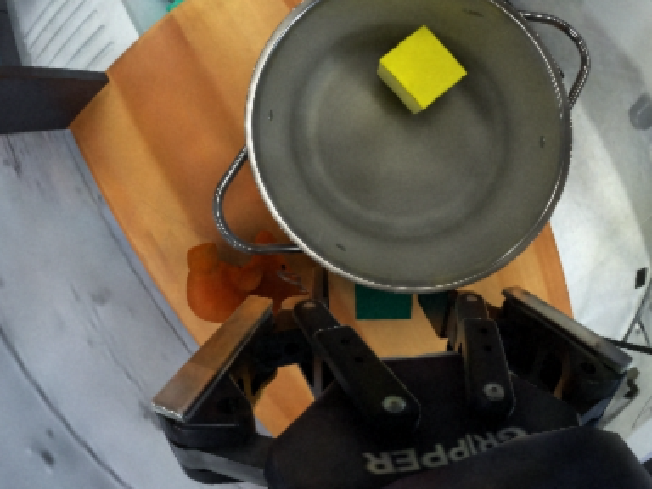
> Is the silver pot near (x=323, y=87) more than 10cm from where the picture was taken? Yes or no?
Yes.
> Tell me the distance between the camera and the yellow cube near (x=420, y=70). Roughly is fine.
Maybe 13cm.
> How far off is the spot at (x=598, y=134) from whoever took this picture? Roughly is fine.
Somewhere near 63cm.
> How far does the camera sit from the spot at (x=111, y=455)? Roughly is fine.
That's 12cm.
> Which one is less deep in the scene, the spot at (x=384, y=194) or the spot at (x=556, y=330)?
The spot at (x=556, y=330).
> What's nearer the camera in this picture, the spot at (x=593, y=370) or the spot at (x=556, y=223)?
Going with the spot at (x=593, y=370).
